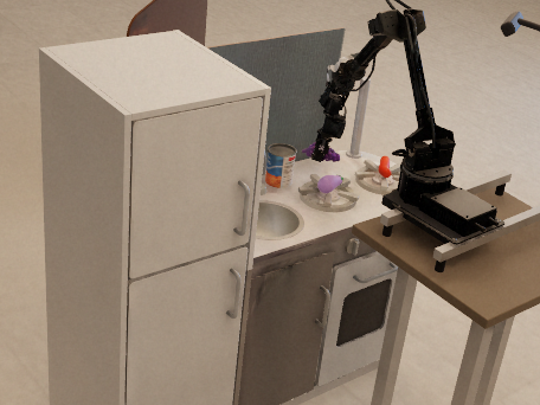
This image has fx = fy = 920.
> Looking at this photo, is the fridge door seen at (173, 320) farther from the camera than the tin can seen at (284, 171)?
Nope
> Looking at this photo, is the spot at pixel (92, 121) farther from the camera than the cupboard door seen at (302, 294)?
Nope
> Looking at this photo, is the spot at pixel (167, 182) farther from the camera than the spot at pixel (355, 327)?
Nope
> Looking at this photo, is the freezer door seen at (181, 209) farther from the camera than the spot at pixel (268, 177)?
Nope
> Any idea how far the spot at pixel (92, 121) is from the freezer door seen at (181, 209)? Measure in m. Just the number.
0.21
> how far away is the spot at pixel (524, 245) from the camera in this shot
Measure in m. Just the number.
1.78
